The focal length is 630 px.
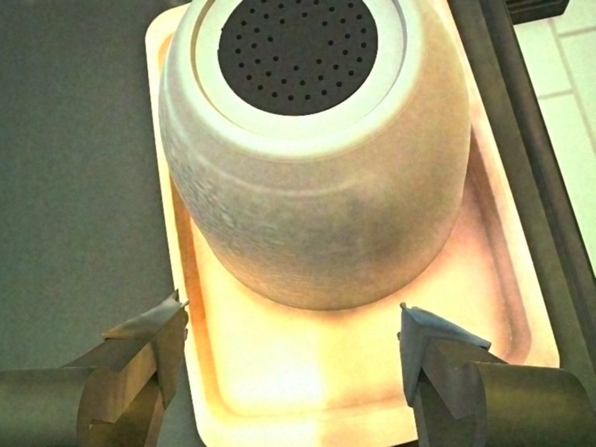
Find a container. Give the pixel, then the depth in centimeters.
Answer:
[262, 206], 19.0 centimeters

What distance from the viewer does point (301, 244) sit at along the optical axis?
201 millimetres

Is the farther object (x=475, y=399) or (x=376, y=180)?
(x=376, y=180)

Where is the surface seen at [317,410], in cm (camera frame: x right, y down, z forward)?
(0.8, 7.7, 26.0)

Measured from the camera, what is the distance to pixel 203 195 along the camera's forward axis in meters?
0.202

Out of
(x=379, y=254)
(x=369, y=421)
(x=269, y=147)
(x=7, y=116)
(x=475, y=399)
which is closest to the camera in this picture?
(x=475, y=399)

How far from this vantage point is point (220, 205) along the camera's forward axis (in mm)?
199

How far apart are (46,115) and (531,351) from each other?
0.257 m

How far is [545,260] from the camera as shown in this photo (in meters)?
0.271

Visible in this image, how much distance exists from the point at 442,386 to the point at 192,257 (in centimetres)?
16.6

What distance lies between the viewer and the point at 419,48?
0.180m

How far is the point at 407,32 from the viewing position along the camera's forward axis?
18.2 centimetres

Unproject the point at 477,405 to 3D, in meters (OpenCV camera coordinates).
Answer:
(0.033, 0.034, 0.116)

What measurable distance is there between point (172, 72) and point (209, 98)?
0.016 metres

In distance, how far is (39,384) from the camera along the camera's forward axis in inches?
4.56

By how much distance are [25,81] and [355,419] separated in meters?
0.240

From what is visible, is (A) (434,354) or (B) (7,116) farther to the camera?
(B) (7,116)

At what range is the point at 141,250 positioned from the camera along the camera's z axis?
29.4 cm
